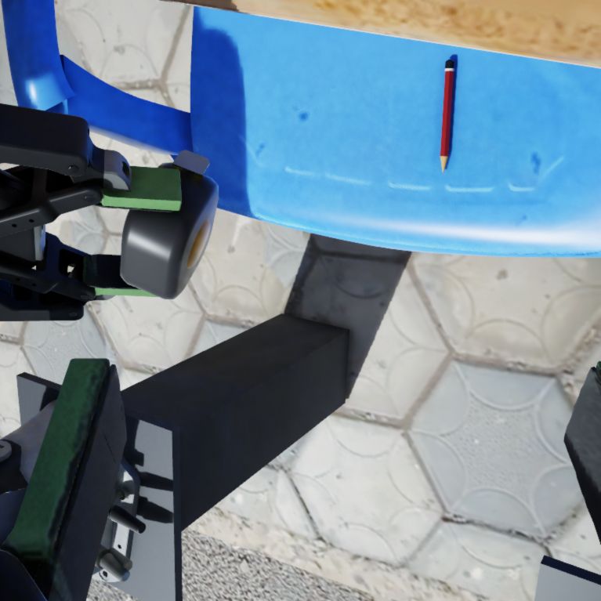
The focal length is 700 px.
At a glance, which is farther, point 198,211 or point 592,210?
point 592,210

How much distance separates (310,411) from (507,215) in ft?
1.972

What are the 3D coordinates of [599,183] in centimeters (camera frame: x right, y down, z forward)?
(22.7, -8.9, 53.4)

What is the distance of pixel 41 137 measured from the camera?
31.2cm

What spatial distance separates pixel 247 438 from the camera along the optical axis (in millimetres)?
954

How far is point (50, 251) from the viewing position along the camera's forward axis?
15.28 inches

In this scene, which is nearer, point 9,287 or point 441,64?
point 9,287

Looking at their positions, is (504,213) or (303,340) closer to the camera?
(504,213)

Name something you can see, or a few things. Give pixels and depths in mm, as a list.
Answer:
- red pencil (447,121): 587 mm

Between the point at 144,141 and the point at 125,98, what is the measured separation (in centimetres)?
4.6

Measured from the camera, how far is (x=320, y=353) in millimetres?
1099

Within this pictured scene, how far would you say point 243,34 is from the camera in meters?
0.668

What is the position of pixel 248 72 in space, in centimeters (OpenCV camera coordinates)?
(-5.0, -21.9, 67.6)

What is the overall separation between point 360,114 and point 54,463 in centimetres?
56.7

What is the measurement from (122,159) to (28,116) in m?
0.046

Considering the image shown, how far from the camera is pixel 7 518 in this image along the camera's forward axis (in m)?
0.106

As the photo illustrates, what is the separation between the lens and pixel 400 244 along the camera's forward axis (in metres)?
0.650

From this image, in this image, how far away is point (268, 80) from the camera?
0.670 metres
